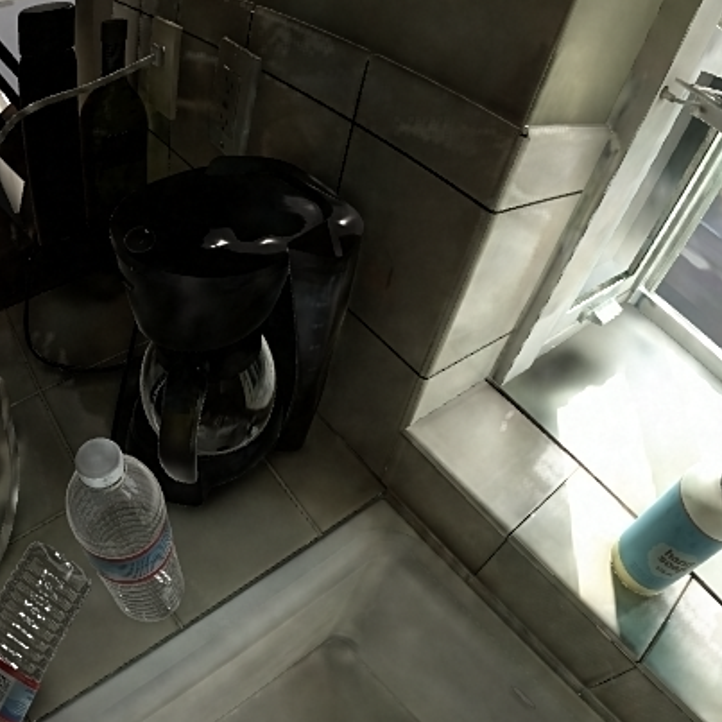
**Question:** If you measured straight from the blue hand soap bottle at pixel 669,547 to the clear water bottle at pixel 25,636 with a ruler, what would you get?
**Answer:** 47.9 cm

**Question:** Give me the range from the camera to pixel 60,163.
**Answer:** 58.1 cm

**Question:** Which one's nearer, pixel 504,335 or pixel 70,651?
**Answer:** pixel 70,651

**Question:** Okay, pixel 572,538 versus the clear water bottle at pixel 25,636: which one's closer to the camera?
**Answer:** the clear water bottle at pixel 25,636

**Question:** Between pixel 696,339 and the blue hand soap bottle at pixel 669,547, what's closest to the camera?
**Answer:** the blue hand soap bottle at pixel 669,547

